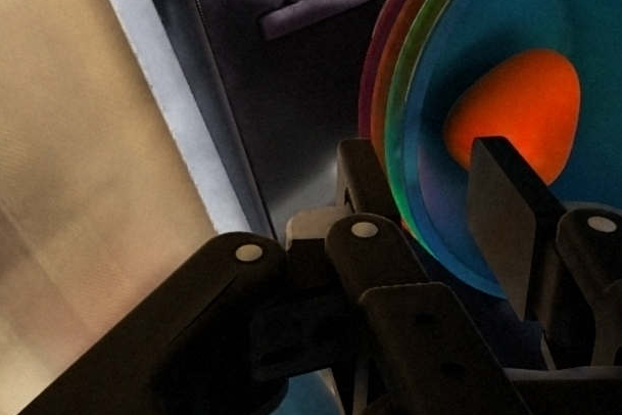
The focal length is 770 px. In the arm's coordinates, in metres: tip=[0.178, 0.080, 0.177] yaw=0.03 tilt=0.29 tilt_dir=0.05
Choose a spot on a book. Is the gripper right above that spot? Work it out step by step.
Book: at (160, 34)
Going straight down, the gripper lands at: (264, 49)
Gap right in the picture ~ -0.030 m
Gap up in the picture ~ 0.002 m
Picture right, in the arm's axes = (cos(yaw), sin(yaw)) = (cos(0.03), sin(0.03)) = (1.000, 0.030)
Picture up, in the arm's axes = (-sin(yaw), cos(yaw)) = (-0.030, 1.000)
Move = gap right * picture right + gap up * picture up = -0.030 * (1.000, 0.030) + 0.002 * (-0.030, 1.000) = (-0.030, 0.001) m
Goal = tip + move = (0.178, 0.080) + (-0.030, 0.001) = (0.148, 0.081) m
Distance to move = sqrt((-0.030)**2 + 0.001**2) = 0.030 m
Lined up (within 0.02 m)? 0.030 >= 0.02, so no
